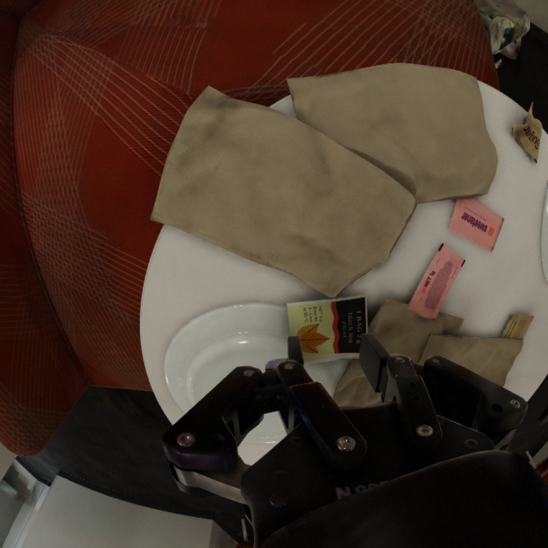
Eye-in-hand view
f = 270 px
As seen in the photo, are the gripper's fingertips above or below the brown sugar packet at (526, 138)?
below
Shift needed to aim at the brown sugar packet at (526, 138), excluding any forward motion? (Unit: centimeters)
right: 19.5, then up: 17.3
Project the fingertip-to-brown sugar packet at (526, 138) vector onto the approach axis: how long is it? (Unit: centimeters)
1.2
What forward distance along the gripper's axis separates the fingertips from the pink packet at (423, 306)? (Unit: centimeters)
4.2
